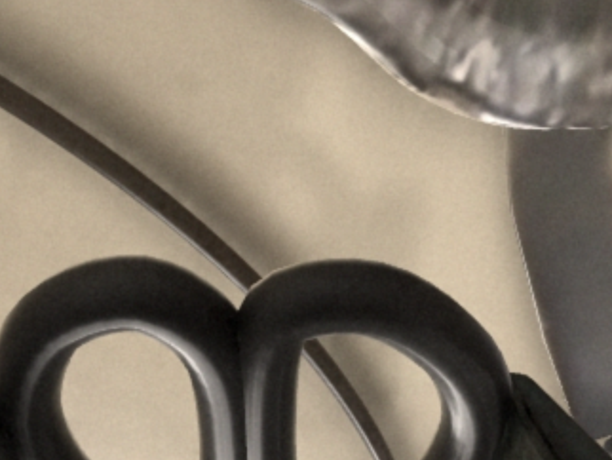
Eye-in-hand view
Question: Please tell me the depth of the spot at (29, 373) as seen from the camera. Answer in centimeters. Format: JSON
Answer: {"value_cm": 8.3}

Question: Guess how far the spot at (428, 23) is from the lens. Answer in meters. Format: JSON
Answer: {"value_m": 0.127}

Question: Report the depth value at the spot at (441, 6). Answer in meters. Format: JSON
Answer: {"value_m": 0.127}

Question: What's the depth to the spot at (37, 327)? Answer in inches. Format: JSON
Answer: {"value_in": 3.1}

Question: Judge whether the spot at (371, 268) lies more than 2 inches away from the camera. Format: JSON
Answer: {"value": true}

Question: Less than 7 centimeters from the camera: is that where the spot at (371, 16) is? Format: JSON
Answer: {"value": false}

